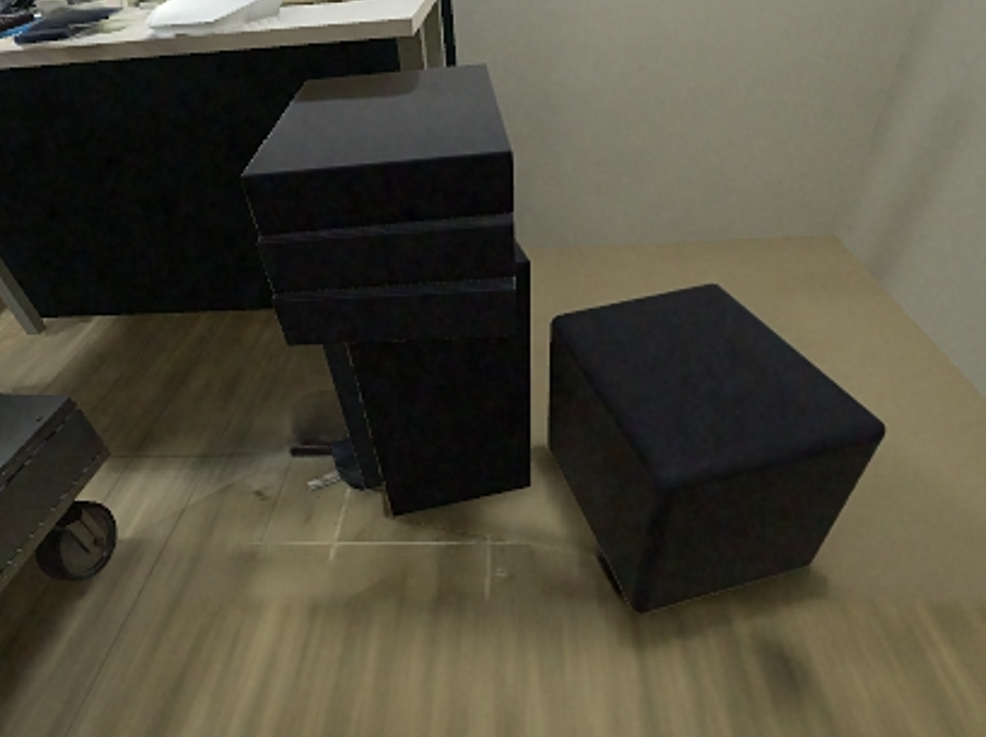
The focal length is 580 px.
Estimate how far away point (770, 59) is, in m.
1.620
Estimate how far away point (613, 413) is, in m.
0.883
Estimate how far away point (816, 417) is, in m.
0.828
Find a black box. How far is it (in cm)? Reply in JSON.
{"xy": [743, 458], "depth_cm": 78.3}
